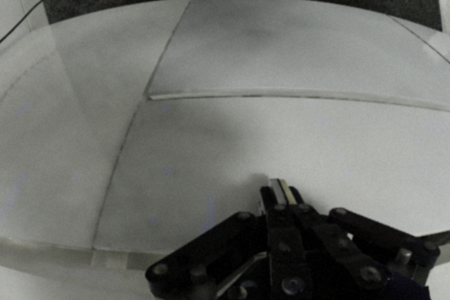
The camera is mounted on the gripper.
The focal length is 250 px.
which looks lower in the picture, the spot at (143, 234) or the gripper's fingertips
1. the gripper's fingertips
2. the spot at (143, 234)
2.

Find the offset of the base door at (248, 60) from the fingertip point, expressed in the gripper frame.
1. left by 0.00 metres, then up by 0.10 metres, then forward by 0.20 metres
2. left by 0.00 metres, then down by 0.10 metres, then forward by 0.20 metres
1.

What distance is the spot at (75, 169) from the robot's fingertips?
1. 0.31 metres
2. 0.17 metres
2.

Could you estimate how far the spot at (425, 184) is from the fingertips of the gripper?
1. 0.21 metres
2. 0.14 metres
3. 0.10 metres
2.

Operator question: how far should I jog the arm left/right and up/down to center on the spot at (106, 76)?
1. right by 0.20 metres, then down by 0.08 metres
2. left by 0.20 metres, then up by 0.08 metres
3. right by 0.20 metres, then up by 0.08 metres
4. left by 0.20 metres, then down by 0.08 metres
2.

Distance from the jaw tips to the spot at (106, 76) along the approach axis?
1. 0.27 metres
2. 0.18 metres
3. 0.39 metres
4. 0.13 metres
2.

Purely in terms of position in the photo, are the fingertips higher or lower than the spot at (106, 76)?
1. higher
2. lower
2.

